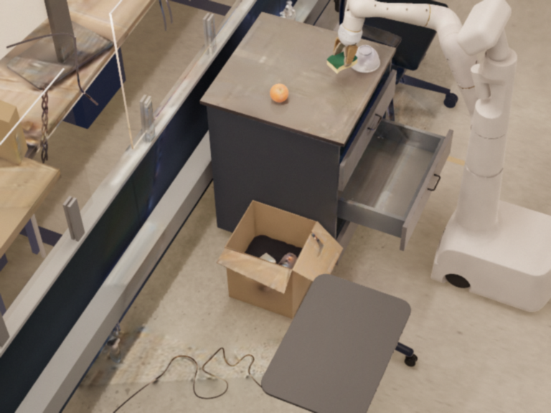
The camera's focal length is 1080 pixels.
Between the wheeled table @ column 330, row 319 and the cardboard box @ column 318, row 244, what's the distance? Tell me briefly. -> Just about 0.69 meters.
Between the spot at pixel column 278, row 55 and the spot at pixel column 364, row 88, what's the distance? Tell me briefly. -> Just about 0.41 meters.
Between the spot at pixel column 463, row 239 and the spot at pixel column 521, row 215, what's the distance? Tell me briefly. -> Just about 0.30 meters.
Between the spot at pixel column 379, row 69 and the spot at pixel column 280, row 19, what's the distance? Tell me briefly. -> Just about 0.52 meters.
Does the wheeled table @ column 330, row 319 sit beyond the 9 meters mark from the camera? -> no
